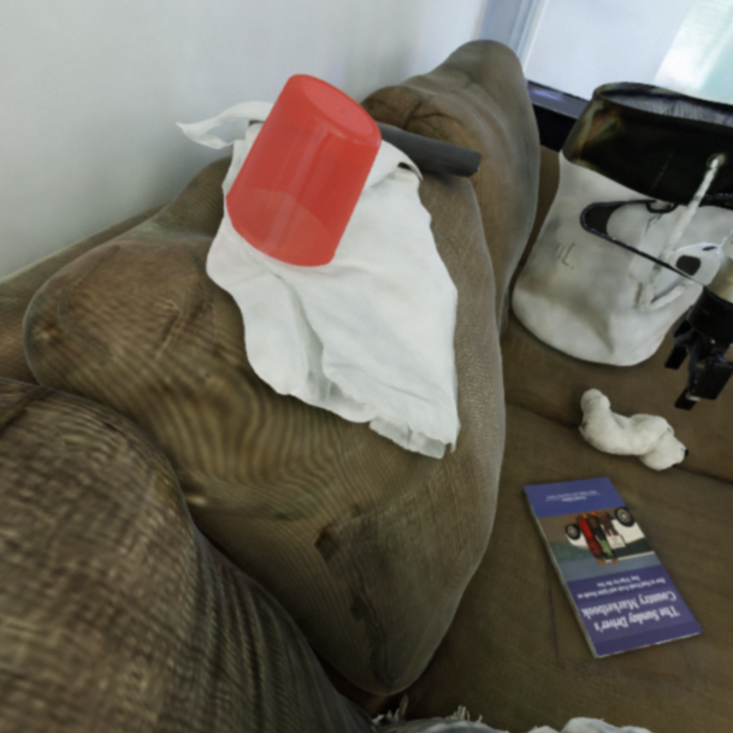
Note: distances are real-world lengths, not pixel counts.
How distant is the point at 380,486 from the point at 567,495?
18.95 inches

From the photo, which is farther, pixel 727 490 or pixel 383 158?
pixel 727 490

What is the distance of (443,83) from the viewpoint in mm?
734

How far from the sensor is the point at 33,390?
194 mm

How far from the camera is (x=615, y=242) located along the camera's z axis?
67.7cm

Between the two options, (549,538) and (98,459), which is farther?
(549,538)

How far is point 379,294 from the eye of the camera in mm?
299

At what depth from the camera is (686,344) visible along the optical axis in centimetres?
61.4

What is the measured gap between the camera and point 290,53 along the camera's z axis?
0.610 meters

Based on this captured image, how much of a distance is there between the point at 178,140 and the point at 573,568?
2.282ft

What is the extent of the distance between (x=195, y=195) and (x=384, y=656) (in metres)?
0.396

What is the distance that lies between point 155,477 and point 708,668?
2.172 ft

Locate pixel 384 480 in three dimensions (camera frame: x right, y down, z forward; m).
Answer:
(0.013, 0.076, 0.286)

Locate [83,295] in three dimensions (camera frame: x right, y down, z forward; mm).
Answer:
(-133, -33, 219)

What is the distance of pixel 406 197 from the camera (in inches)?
15.47

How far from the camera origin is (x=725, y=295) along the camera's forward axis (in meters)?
0.496

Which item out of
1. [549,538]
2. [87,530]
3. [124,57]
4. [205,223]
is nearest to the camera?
[87,530]
